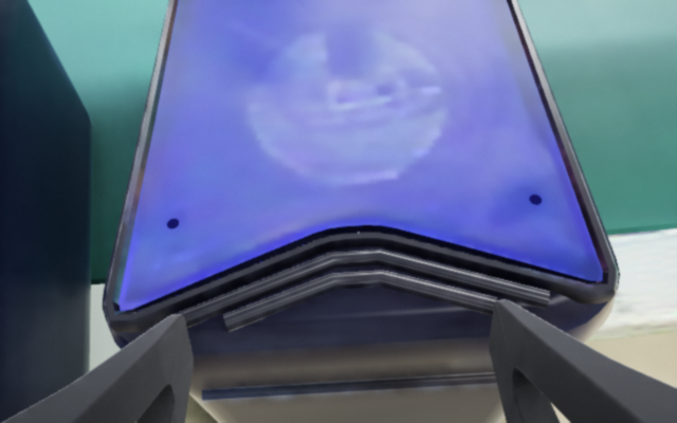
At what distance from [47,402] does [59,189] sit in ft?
0.610

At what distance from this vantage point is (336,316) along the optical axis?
12.6cm

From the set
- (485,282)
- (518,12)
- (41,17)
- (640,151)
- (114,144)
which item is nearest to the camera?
(485,282)

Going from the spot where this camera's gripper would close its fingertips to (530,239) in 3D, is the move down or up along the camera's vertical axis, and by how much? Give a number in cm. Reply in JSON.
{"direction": "up", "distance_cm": 1.9}

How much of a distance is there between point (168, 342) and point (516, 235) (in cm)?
8.6

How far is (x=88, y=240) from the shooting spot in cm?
25.2

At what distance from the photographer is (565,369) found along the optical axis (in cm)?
8.0

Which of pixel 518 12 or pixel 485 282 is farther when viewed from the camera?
pixel 518 12

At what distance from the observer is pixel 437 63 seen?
0.169 m

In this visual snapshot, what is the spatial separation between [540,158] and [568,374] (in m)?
0.081

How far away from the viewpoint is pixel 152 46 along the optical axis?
1.144 feet

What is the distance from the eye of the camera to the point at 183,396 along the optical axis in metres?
0.109

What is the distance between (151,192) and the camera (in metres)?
0.147

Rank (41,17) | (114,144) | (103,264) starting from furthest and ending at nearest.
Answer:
1. (41,17)
2. (114,144)
3. (103,264)

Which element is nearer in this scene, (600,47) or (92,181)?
(92,181)

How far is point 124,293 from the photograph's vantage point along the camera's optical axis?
13.0 cm

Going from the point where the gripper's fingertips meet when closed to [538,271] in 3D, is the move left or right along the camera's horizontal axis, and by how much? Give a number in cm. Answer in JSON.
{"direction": "right", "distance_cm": 4.9}

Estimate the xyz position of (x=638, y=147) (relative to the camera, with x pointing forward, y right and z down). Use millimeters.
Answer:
(279, 161, -34)

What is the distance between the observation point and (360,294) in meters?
0.128

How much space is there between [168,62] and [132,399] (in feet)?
0.417

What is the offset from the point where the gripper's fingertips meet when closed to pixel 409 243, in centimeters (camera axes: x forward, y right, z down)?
(1.7, 1.8, -1.8)

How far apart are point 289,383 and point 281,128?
0.074 metres

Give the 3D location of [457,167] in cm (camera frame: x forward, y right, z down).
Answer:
(14.5, 3.3, -1.2)

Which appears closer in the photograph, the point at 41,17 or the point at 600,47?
the point at 600,47

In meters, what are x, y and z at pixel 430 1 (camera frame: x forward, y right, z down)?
(0.188, 0.033, -0.076)

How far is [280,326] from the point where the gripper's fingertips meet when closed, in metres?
0.018

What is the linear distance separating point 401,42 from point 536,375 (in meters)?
0.121
